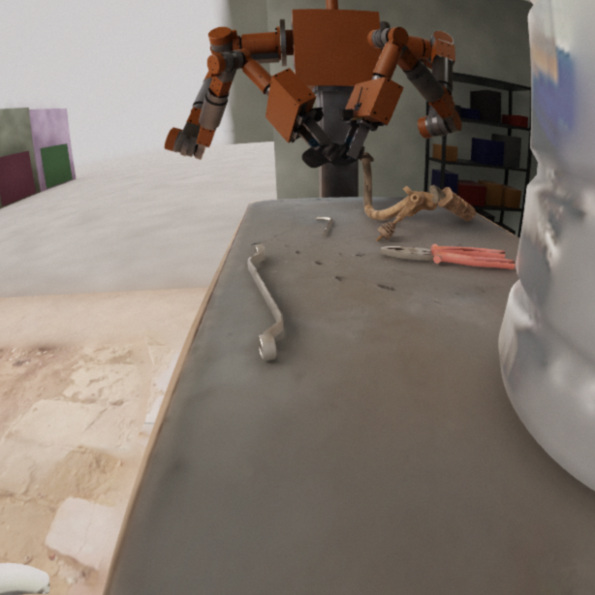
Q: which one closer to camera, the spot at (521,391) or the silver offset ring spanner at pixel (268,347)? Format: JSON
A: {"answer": "spot at (521,391)"}
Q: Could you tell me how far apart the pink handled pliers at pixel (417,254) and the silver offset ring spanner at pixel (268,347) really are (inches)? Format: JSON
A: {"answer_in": 12.0}
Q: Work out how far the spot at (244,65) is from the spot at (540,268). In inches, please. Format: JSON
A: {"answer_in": 28.6}
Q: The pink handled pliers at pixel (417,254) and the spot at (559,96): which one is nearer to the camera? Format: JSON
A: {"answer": "spot at (559,96)"}
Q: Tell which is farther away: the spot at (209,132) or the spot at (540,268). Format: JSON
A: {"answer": "spot at (209,132)"}
